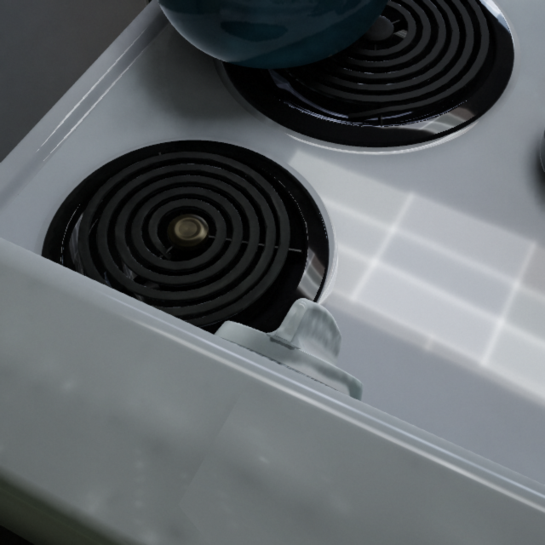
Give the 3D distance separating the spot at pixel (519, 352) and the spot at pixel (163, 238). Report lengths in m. 0.261m
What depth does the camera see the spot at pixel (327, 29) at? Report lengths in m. 0.511m
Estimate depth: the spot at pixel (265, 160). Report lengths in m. 0.515m
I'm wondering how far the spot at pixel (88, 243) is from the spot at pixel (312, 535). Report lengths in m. 0.352m
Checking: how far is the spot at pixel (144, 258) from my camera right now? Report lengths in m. 0.458m
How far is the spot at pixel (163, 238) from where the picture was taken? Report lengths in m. 0.523m
